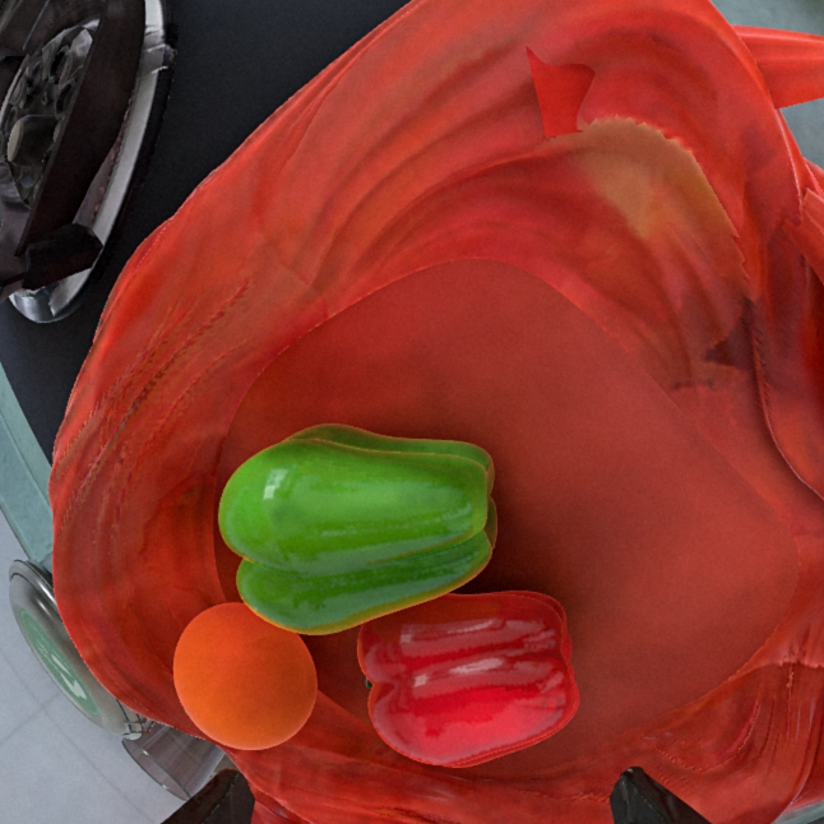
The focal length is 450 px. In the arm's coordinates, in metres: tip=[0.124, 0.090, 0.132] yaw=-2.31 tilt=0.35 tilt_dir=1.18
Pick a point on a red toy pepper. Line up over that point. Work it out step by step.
Red toy pepper: at (468, 712)
Going straight down, the gripper lands at: (490, 642)
Gap right in the picture ≈ -0.002 m
Gap up in the picture ≈ -0.020 m
Picture right, in the arm's axes = (cos(yaw), sin(yaw)) = (cos(-2.31), sin(-2.31)) = (-0.674, -0.739)
Picture up, in the arm's axes = (-sin(yaw), cos(yaw)) = (0.739, -0.674)
Move = gap right × picture right + gap up × picture up = -0.002 × (-0.674, -0.739) + (-0.020) × (0.739, -0.674) = (-0.013, 0.015) m
Target = tip + move = (0.124, 0.090) + (-0.013, 0.015) = (0.111, 0.105) m
Length of the move = √((-0.013)² + 0.015²) = 0.01985 m
Lined up before the move (within 0.02 m)? 0.01985 < 0.02, so yes
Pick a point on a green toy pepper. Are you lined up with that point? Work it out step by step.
Green toy pepper: at (332, 490)
Going straight down, the gripper lands at: (490, 642)
Gap right in the picture ≈ -0.040 m
Gap up in the picture ≈ 0.057 m
Picture right, in the arm's axes = (cos(yaw), sin(yaw)) = (cos(-2.31), sin(-2.31)) = (-0.674, -0.739)
Picture up, in the arm's axes = (-sin(yaw), cos(yaw)) = (0.739, -0.674)
Move = gap right × picture right + gap up × picture up = -0.040 × (-0.674, -0.739) + 0.057 × (0.739, -0.674) = (0.069, -0.009) m
Target = tip + move = (0.124, 0.090) + (0.069, -0.009) = (0.193, 0.081) m
Length of the move = √(0.069² + (-0.009)²) = 0.070 m
Lined up (within 0.02 m)? 0.070 ≥ 0.02, so no
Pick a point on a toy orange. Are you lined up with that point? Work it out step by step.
Toy orange: at (225, 666)
Going straight down, the gripper lands at: (490, 642)
Gap right in the picture ≈ -0.111 m
Gap up in the picture ≈ -0.042 m
Picture right, in the arm's axes = (cos(yaw), sin(yaw)) = (cos(-2.31), sin(-2.31)) = (-0.674, -0.739)
Picture up, in the arm's axes = (-sin(yaw), cos(yaw)) = (0.739, -0.674)
Move = gap right × picture right + gap up × picture up = -0.111 × (-0.674, -0.739) + (-0.042) × (0.739, -0.674) = (0.044, 0.110) m
Target = tip + move = (0.124, 0.090) + (0.044, 0.110) = (0.168, 0.200) m
Length of the move = √(0.044² + 0.110²) = 0.118 m
Lined up (within 0.02 m)? 0.118 ≥ 0.02, so no
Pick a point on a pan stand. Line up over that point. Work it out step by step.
Pan stand: at (27, 249)
Going straight down, the gripper lands at: (490, 642)
Gap right in the picture ≈ -0.200 m
Gap up in the picture ≈ 0.147 m
Picture right, in the arm's axes = (cos(yaw), sin(yaw)) = (cos(-2.31), sin(-2.31)) = (-0.674, -0.739)
Picture up, in the arm's axes = (-sin(yaw), cos(yaw)) = (0.739, -0.674)
Move = gap right × picture right + gap up × picture up = -0.200 × (-0.674, -0.739) + 0.147 × (0.739, -0.674) = (0.243, 0.049) m
Target = tip + move = (0.124, 0.090) + (0.243, 0.049) = (0.367, 0.139) m
Length of the move = √(0.243² + 0.049²) = 0.248 m
Lined up before the move (within 0.02 m)? 0.248 ≥ 0.02, so no
